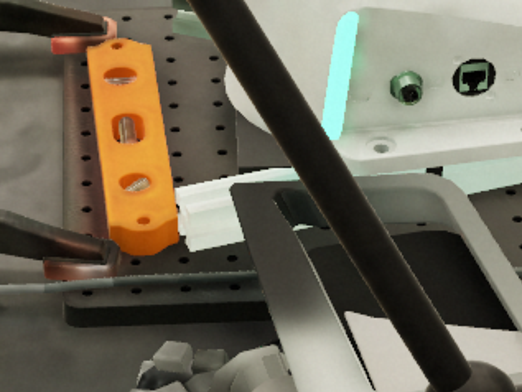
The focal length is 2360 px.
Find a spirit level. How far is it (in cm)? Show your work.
Pixel: (145, 165)
Endpoints: (99, 151), (166, 142)
Span in the image = √((166 − 99)² + (151 − 142)²) = 68 px
True span ≈ 3.7 cm
Depth = focal length × true span ÷ span in the image = 2360 × 3.7 ÷ 68 = 128.4 cm
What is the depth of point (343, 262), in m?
1.140
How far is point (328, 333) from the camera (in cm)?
107.1
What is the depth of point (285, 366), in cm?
112.2
